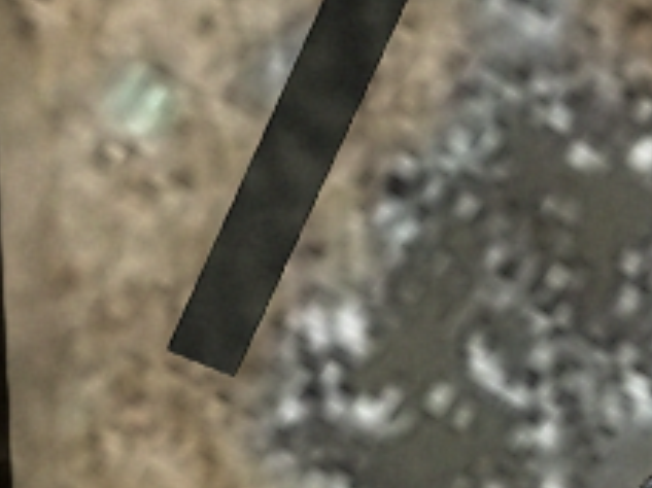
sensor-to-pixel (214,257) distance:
228 mm
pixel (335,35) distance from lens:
220 mm
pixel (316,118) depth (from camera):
223 mm
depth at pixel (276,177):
225 mm
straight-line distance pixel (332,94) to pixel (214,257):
29 mm
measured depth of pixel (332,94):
222 mm
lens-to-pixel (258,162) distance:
224 mm
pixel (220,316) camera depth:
230 mm
